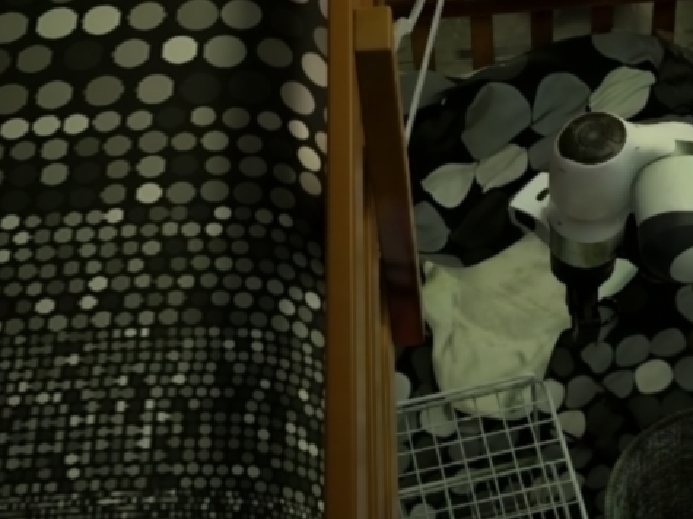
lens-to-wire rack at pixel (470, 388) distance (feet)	5.7
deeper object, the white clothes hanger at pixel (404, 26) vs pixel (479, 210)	pixel (479, 210)
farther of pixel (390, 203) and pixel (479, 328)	pixel (479, 328)
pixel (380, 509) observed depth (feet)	3.6
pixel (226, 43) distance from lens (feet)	4.5
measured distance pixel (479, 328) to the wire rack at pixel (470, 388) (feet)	1.5
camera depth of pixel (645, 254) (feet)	5.2
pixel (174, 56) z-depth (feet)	4.5
